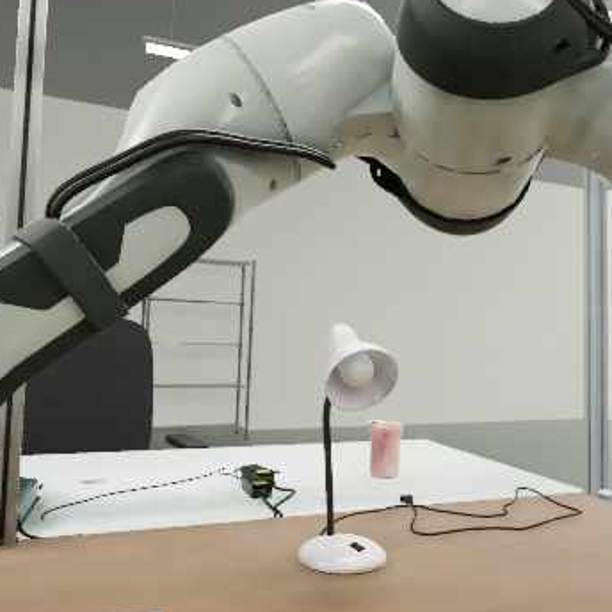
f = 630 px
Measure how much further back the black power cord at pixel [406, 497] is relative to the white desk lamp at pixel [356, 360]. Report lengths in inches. about 15.9 inches
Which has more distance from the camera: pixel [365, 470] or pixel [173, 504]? pixel [365, 470]
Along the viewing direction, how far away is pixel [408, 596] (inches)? about 33.7 inches
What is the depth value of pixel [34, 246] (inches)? about 12.6 inches
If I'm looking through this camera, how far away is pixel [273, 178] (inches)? about 16.2 inches
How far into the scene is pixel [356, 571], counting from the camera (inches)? about 36.6 inches
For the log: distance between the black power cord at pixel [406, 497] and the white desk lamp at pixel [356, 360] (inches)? about 21.0 inches
